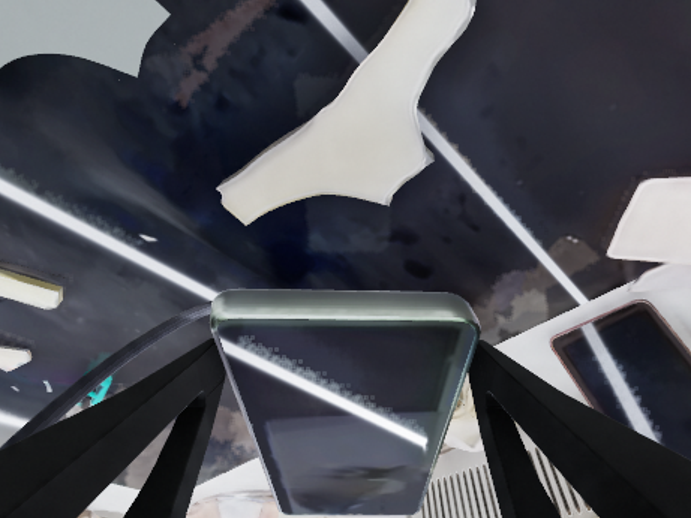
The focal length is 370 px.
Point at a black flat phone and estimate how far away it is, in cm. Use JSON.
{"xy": [309, 369], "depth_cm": 11.3}
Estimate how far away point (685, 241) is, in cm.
21.3
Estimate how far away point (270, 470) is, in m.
0.161
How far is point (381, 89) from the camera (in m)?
0.157
